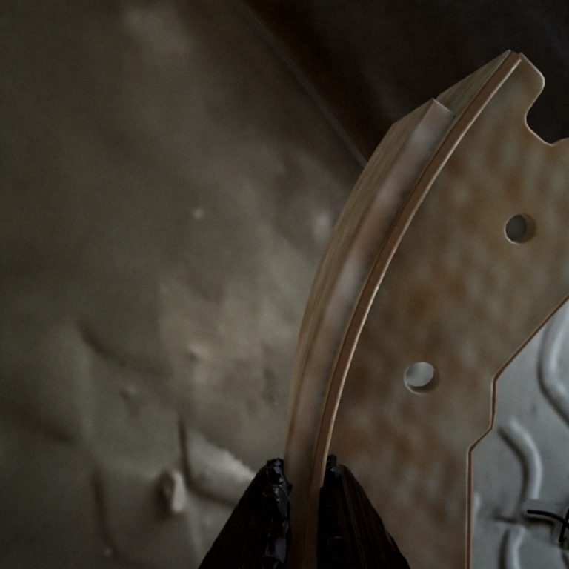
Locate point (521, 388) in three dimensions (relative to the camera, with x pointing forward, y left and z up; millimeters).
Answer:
(169, -64, -28)

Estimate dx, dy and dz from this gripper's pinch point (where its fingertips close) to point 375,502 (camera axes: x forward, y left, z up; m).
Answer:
(0.007, -0.012, -0.004)

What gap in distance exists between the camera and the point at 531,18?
144 millimetres

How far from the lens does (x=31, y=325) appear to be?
14.0cm

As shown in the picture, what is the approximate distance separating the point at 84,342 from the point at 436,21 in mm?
108

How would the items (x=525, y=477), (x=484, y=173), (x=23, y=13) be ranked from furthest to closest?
(x=525, y=477)
(x=23, y=13)
(x=484, y=173)

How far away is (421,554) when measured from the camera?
0.345ft

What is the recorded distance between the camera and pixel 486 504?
0.555 feet

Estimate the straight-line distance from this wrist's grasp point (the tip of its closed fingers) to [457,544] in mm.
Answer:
29

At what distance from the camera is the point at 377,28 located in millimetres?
142

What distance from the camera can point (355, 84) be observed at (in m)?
0.142

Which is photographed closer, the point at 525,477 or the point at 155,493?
the point at 155,493

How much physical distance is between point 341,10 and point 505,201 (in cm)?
7.0

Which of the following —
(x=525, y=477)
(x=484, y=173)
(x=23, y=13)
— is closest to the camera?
(x=484, y=173)

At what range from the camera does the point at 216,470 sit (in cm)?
15.2

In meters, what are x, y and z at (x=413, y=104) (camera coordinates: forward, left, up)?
(0.145, -0.030, 0.042)

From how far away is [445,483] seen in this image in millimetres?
103

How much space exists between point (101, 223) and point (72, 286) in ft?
0.052

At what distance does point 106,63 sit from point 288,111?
0.142 feet

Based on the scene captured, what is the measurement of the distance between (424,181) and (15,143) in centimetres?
10.0

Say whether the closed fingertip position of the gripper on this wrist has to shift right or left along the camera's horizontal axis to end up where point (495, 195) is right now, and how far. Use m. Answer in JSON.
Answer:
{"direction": "right", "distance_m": 0.029}

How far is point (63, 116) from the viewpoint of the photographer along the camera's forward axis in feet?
0.457

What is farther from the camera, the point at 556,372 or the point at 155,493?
the point at 556,372

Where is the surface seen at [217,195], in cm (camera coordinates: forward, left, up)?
(14.8, 1.6, 2.1)

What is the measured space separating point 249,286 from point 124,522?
0.063 metres

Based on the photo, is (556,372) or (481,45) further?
(556,372)

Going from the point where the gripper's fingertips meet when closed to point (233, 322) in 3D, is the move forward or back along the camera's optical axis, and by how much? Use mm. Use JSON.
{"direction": "forward", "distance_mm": 54}
